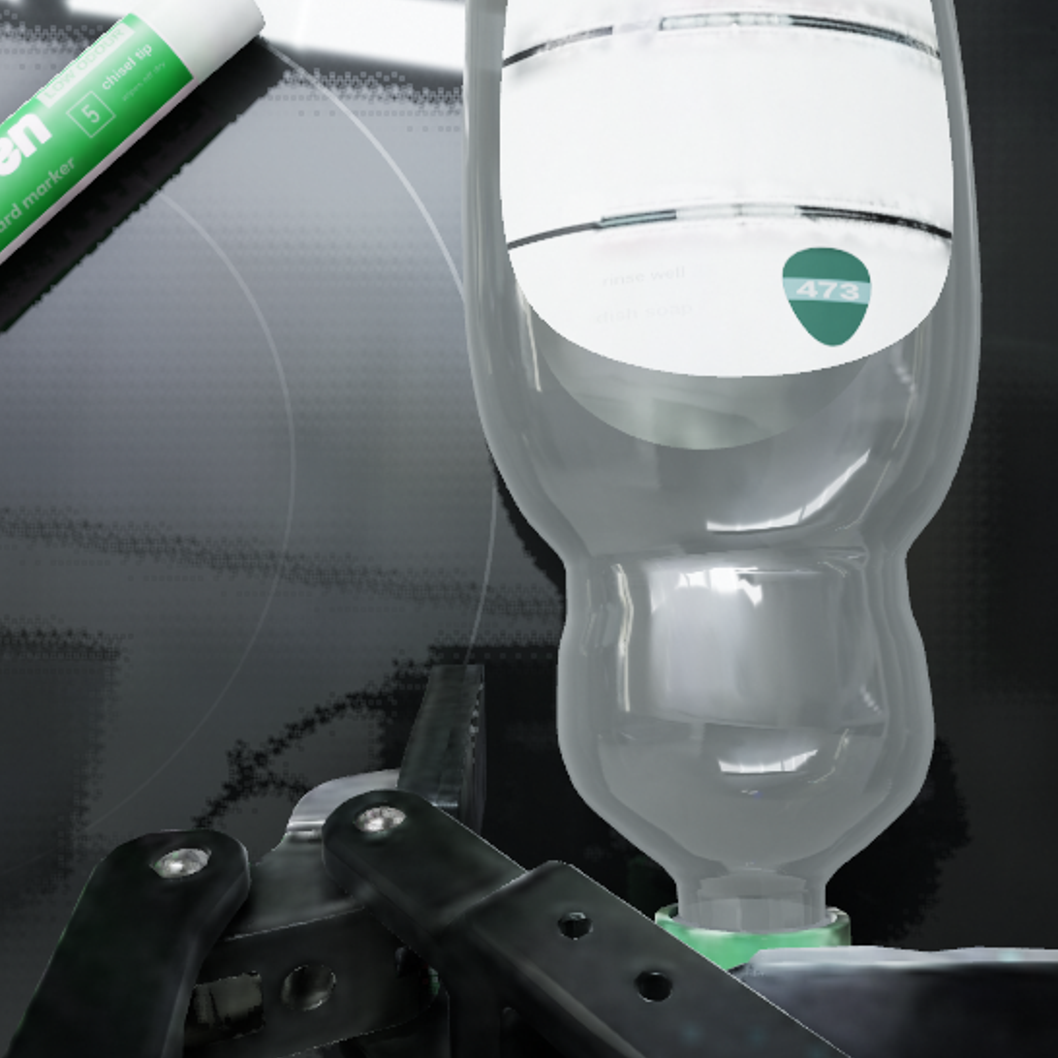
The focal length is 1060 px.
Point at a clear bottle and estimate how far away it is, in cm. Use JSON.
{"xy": [721, 529], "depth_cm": 15.6}
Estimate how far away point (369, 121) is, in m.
0.221
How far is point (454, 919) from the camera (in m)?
0.090
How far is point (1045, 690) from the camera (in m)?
0.200
